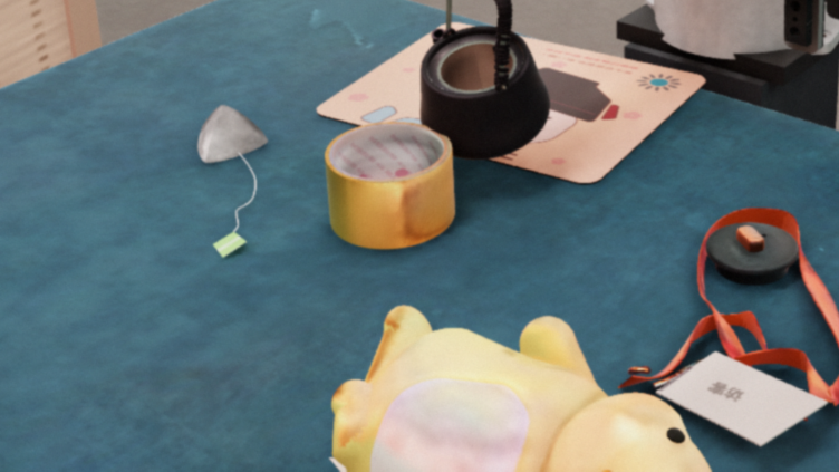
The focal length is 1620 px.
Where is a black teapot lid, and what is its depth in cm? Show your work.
Location: (771, 258)
Edge pixels: (707, 253), (798, 253)
Size in the image = 798 − 707 = 91 px
Physical size ≈ 6.0 cm
Depth = focal length × physical size / size in the image = 1620 × 6.0 / 91 = 106.8 cm
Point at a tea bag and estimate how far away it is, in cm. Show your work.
Location: (213, 138)
Edge pixels: (197, 143), (252, 121)
Size in the image = √((252 − 197)² + (143 − 121)²) = 59 px
Physical size ≈ 4.7 cm
Depth = focal length × physical size / size in the image = 1620 × 4.7 / 59 = 129.1 cm
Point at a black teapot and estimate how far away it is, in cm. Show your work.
Location: (504, 119)
Edge pixels: (423, 58), (534, 61)
Size in the image = √((534 − 423)² + (61 − 58)²) = 111 px
Physical size ≈ 8.1 cm
Depth = focal length × physical size / size in the image = 1620 × 8.1 / 111 = 118.2 cm
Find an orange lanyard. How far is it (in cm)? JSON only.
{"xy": [772, 406], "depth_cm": 91.6}
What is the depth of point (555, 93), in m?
1.335
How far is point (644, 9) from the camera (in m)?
1.460
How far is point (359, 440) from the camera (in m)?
0.812
